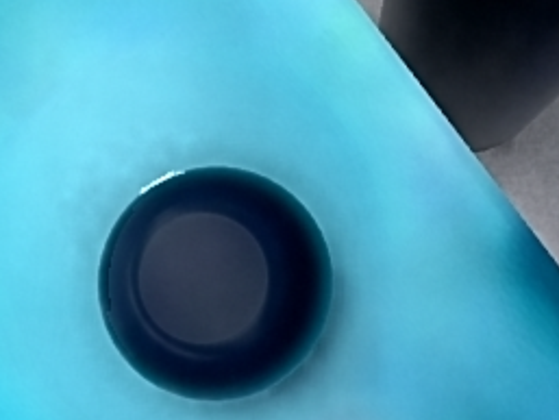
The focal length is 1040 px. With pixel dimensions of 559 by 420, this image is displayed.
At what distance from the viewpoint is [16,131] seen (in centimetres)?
28.7

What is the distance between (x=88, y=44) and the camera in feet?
0.946

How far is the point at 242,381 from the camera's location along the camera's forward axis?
0.254 meters

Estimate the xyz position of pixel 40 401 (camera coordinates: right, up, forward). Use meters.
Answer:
(-0.063, -0.050, 0.279)

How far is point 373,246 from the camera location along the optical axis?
27.9 centimetres

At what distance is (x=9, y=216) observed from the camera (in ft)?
0.934

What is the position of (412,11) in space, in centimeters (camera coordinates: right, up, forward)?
(6.6, 9.8, 50.7)

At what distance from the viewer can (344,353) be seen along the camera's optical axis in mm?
277

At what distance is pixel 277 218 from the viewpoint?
252 mm

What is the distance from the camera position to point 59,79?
288 millimetres

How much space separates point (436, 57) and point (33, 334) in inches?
12.09

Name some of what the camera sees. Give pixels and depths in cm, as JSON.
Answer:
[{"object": "round dark container", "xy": [242, 253], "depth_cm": 24.8}]
